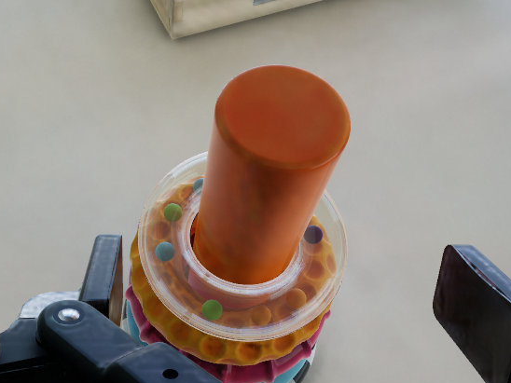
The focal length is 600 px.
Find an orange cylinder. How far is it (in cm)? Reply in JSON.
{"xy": [257, 188], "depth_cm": 17.2}
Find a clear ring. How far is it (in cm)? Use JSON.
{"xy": [171, 222], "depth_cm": 23.1}
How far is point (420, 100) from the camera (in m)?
0.431
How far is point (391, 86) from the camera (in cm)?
43.7
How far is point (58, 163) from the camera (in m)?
0.392
